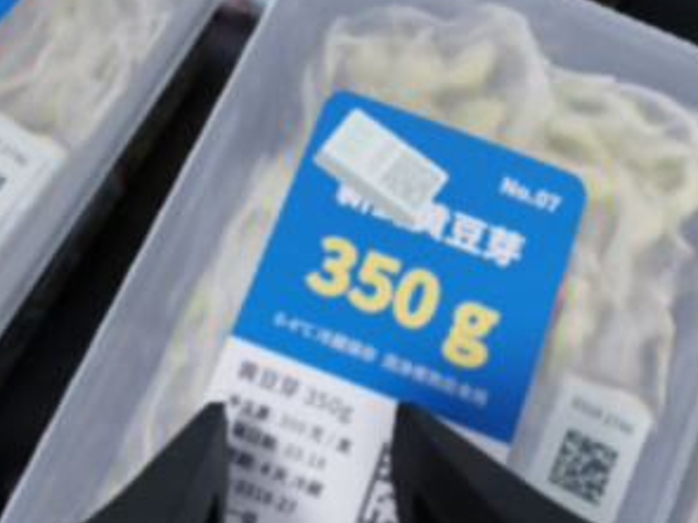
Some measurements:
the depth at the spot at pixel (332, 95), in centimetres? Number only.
11.1

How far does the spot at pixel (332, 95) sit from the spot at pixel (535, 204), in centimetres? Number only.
5.0

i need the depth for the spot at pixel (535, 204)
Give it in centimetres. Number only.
11.2

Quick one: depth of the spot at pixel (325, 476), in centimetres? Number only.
9.0

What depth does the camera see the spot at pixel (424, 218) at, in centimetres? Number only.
10.6

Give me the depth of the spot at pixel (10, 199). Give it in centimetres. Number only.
9.6

